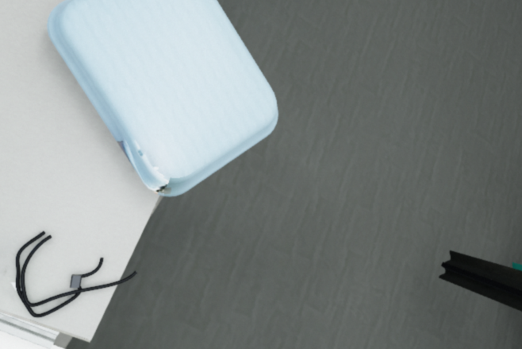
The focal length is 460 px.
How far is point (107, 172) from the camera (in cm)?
82.1
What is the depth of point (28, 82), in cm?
79.8
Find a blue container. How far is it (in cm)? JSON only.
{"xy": [149, 59], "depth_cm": 72.8}
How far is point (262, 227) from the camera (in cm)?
196.7
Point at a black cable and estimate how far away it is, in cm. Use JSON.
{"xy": [78, 279], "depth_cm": 76.5}
